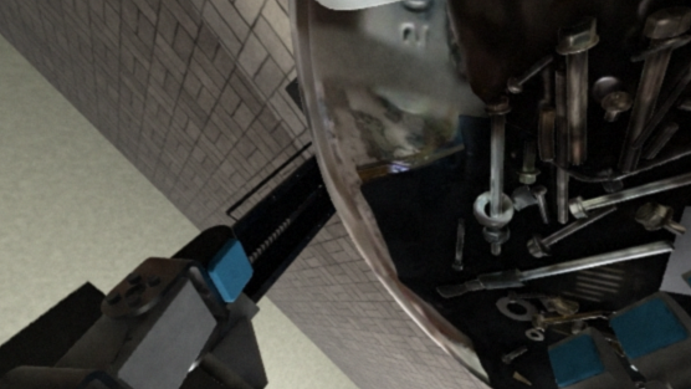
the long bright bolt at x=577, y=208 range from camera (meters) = 0.142
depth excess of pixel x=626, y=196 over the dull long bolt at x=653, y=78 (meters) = 0.029
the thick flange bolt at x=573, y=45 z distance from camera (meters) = 0.105
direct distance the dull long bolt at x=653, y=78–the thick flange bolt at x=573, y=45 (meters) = 0.030
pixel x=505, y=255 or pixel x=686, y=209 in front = pixel x=686, y=209
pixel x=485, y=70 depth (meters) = 0.140
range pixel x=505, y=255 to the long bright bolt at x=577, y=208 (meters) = 0.066
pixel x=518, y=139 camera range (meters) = 0.148
